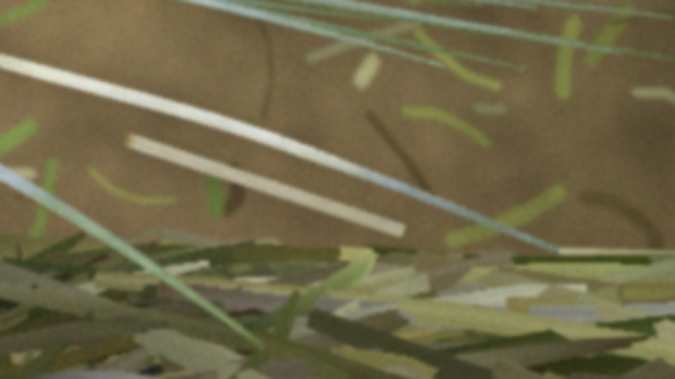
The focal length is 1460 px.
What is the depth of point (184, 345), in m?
0.348
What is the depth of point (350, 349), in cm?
32.4
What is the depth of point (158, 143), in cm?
49.8
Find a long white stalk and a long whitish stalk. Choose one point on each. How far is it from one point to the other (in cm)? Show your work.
Long white stalk: pixel (177, 156), depth: about 49.5 cm
Long whitish stalk: pixel (7, 175), depth: about 36.2 cm
Difference in the image plane: about 4.8 cm
Depth difference = 49.5 - 36.2 = 13.3 cm
Straight-line distance = sqrt(difference in the image plane^2 + depth difference^2) = sqrt(4.8^2 + 13.3^2) = 14.1 cm
